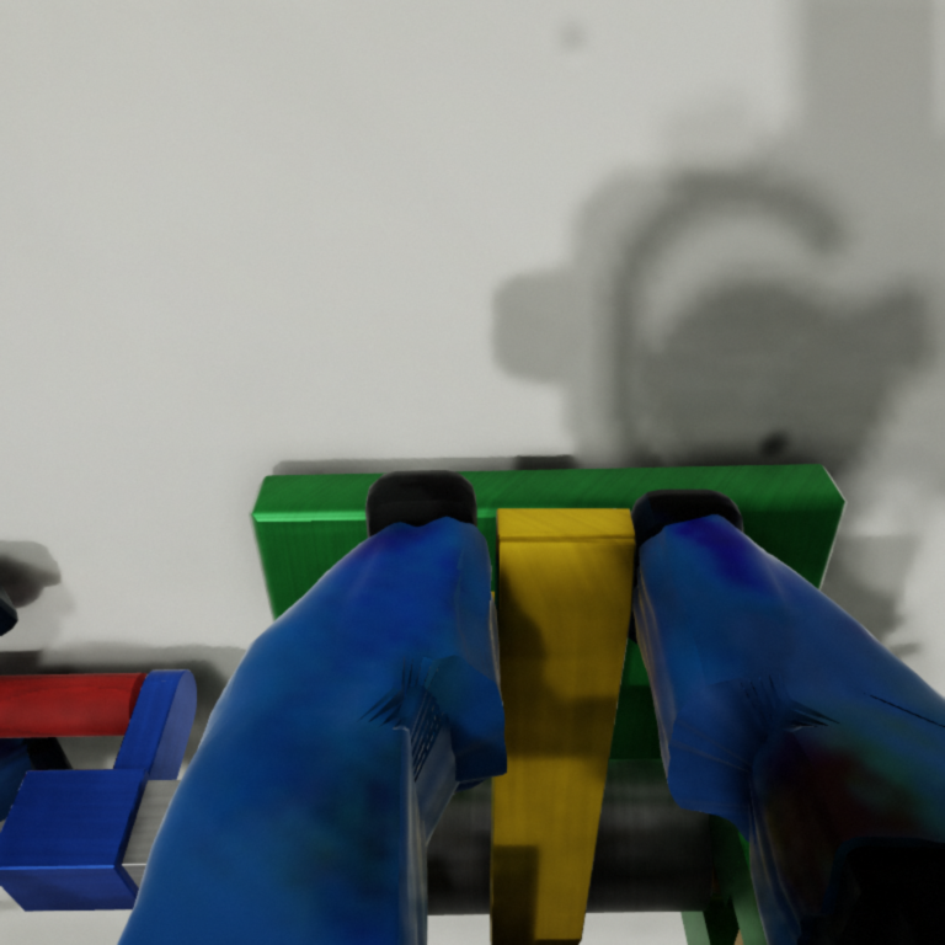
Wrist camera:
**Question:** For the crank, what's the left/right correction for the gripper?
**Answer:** left 6.4 centimetres

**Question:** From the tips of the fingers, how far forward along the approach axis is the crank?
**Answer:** about 0.8 centimetres

